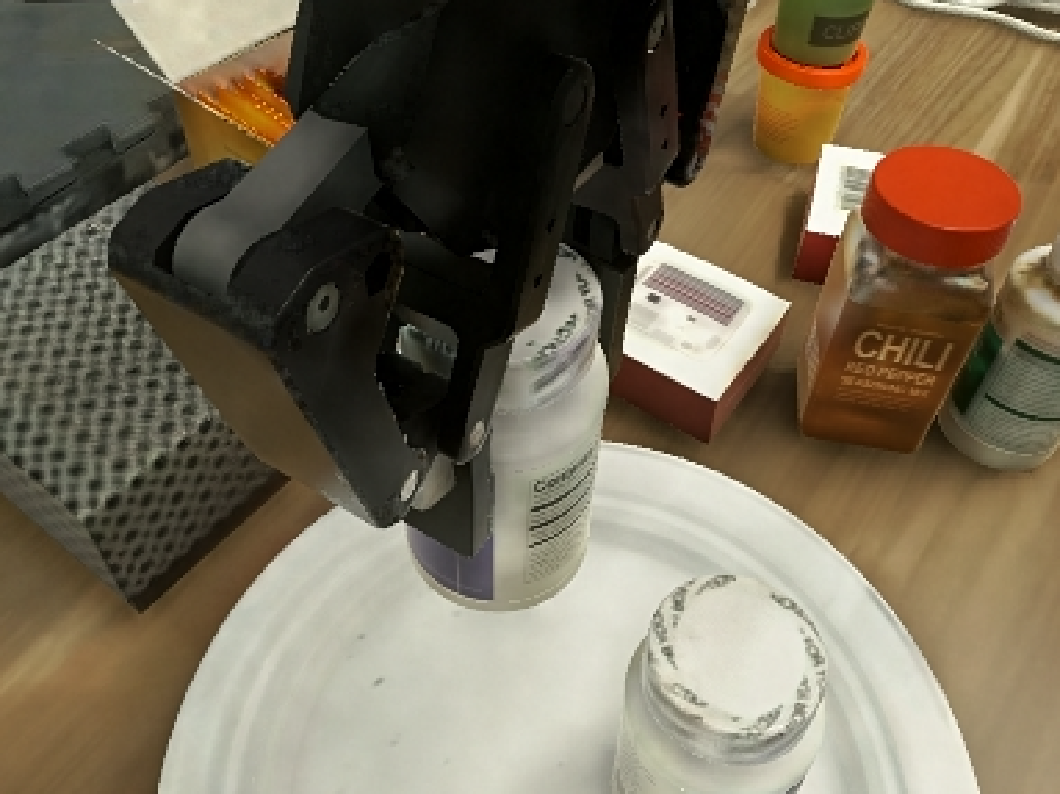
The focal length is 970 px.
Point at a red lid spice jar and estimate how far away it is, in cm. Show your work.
Position in the image: (906, 369)
Edges: (813, 313), (959, 368)
Size in the image = √((959 - 813)² + (368 - 313)²) = 156 px
Physical size ≈ 5.4 cm
Depth = focal length × physical size / size in the image = 970 × 5.4 / 156 = 33.6 cm
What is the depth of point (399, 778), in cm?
27.8
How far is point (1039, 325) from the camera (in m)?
0.31
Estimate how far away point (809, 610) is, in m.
0.30
